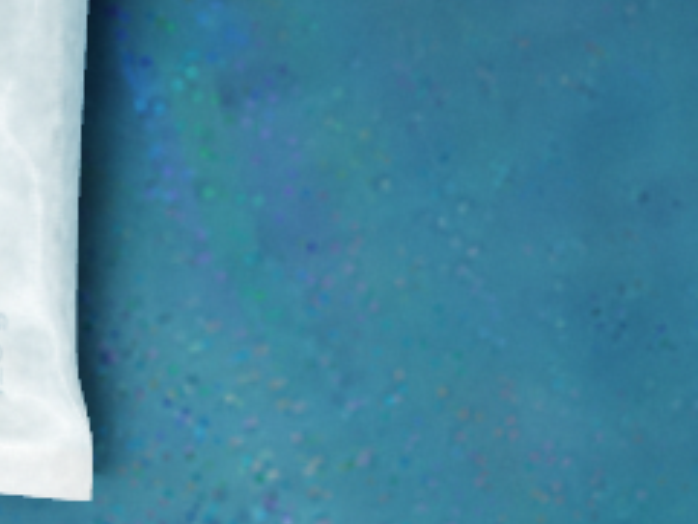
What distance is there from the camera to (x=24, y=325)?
0.267 metres

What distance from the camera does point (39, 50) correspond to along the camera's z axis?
0.812 feet

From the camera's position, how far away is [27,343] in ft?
0.880

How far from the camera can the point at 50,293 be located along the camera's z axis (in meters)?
0.266

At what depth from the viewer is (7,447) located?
0.279m

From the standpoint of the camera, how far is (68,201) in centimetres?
26.1

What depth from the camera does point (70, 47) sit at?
251 mm
